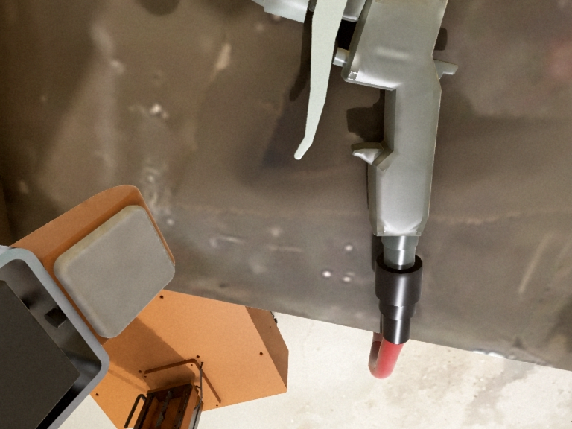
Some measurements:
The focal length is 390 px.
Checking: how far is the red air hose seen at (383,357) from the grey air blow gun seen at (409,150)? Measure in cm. 12.6cm.
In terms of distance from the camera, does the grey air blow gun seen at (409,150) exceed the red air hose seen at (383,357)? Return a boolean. False
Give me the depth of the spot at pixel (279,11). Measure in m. 0.137m.
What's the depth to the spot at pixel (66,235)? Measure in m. 0.083m.
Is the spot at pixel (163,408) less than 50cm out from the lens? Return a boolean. False
